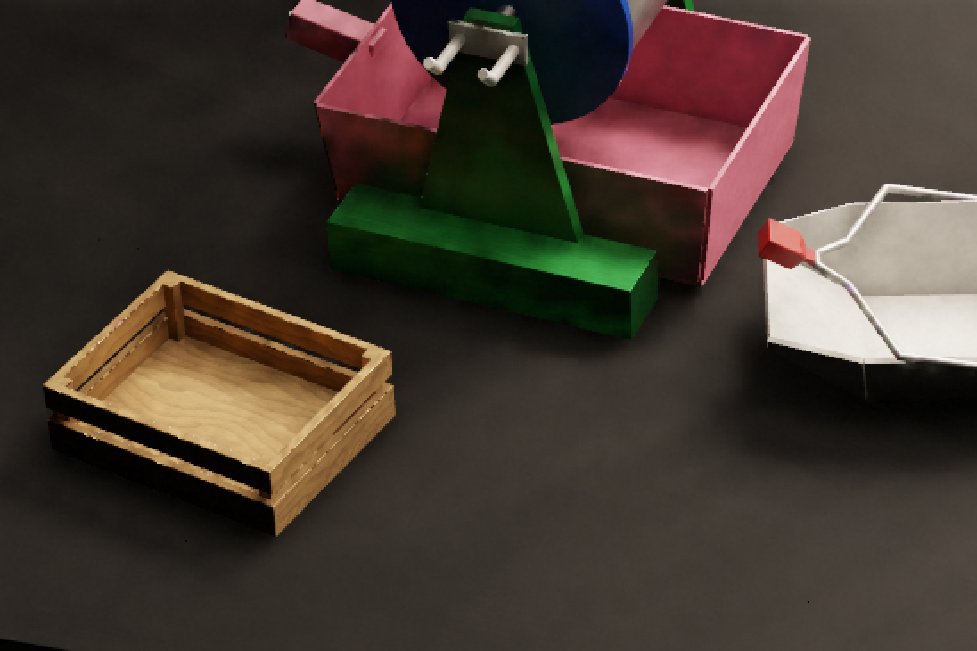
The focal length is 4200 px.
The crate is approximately 0.12 meters in width.
